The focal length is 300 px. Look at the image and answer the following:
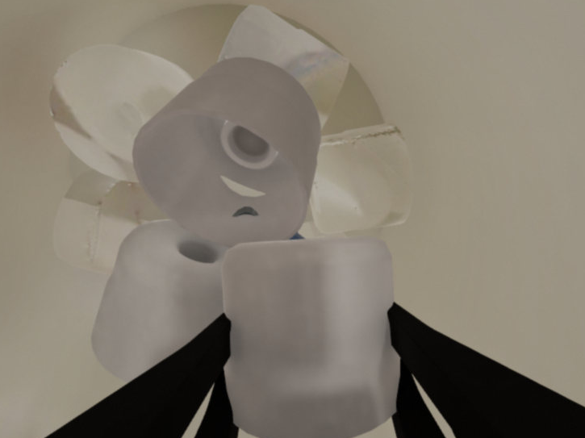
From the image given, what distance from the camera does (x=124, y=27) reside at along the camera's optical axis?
168mm

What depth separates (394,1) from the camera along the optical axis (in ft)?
0.352

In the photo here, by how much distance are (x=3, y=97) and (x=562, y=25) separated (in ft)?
0.611

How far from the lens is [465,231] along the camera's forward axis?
0.460ft

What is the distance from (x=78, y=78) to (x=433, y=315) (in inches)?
7.72

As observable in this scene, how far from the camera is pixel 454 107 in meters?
0.123

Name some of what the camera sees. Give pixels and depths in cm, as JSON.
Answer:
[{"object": "white cylinder", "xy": [264, 123], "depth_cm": 9.4}]

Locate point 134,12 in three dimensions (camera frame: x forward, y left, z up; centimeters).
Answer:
(15.9, 7.3, 9.6)

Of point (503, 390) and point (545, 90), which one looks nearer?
point (503, 390)

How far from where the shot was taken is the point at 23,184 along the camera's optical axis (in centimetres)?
16.1

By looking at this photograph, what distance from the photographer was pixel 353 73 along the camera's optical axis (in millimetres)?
192

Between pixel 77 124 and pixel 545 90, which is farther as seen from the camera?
pixel 77 124

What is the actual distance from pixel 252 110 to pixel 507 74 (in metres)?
0.077

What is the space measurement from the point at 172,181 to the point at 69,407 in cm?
11.5

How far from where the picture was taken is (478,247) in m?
0.132

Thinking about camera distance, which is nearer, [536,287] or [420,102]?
[536,287]

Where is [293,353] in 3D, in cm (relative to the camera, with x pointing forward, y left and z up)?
(7.6, -0.1, -3.5)

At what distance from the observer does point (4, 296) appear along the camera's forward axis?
144 millimetres
